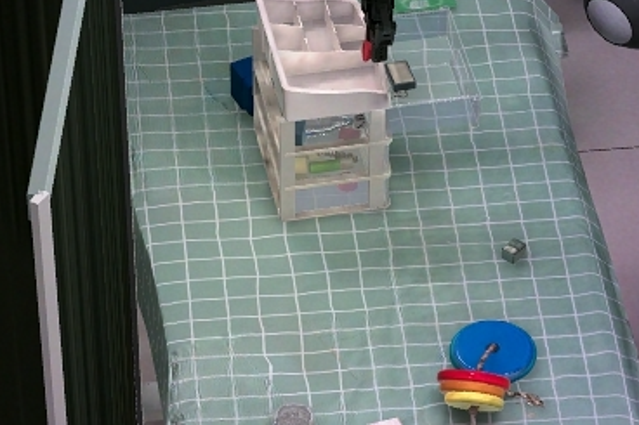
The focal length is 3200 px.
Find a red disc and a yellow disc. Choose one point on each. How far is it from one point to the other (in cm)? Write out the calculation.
Red disc: pixel (471, 377), depth ~ 417.6 cm
Yellow disc: pixel (474, 399), depth ~ 416.7 cm
Difference across the image ~ 2.9 cm
Depth difference = 417.6 - 416.7 = 0.9 cm
Total distance = sqrt(difference across the image**2 + depth difference**2) = sqrt(2.9**2 + 0.9**2) = 3.0 cm
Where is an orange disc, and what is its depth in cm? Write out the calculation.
Position in the image: (457, 385)
Edges: (439, 386), (503, 390)
Size in the image = sqrt((503 - 439)**2 + (390 - 386)**2) = 64 px
Actual size ~ 8.3 cm
Distance = focal length * actual size / size in the image = 3200 * 8.3 / 64 = 415.0 cm
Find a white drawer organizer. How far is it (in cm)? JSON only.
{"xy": [306, 47], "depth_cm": 446.0}
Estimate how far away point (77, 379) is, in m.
3.22
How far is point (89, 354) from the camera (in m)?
3.32
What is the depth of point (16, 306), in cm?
407.6
